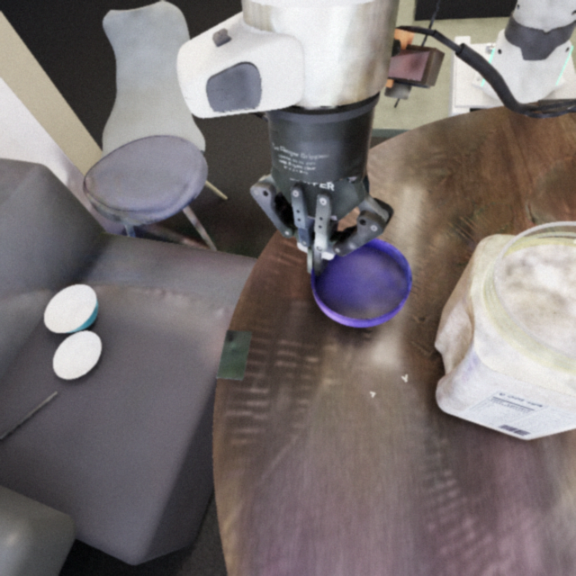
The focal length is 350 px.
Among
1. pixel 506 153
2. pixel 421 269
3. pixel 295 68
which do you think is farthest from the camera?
pixel 506 153

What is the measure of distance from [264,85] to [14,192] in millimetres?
1217

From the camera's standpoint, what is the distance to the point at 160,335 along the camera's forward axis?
1.127 m

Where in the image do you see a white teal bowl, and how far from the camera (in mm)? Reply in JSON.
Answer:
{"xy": [76, 307], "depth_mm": 1219}

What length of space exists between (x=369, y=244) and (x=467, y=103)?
642mm

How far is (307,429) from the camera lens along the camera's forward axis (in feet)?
1.030

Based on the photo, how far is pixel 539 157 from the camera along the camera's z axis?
42.8 cm

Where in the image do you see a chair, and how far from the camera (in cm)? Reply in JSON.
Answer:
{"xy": [155, 112], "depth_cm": 167.2}

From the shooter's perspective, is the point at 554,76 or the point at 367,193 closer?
the point at 367,193

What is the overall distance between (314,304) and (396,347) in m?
0.094

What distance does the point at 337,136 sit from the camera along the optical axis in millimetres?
222

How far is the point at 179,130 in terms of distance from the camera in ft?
5.317

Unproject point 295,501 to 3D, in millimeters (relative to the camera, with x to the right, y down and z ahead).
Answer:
(6, 176, 288)

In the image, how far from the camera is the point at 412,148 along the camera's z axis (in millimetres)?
466

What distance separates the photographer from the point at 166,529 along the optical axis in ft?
3.064

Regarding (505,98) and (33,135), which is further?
(33,135)

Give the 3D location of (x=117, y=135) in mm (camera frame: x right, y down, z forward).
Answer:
(-810, -724, 1658)

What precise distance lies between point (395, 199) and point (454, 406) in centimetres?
25.3

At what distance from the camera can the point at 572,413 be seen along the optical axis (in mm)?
200
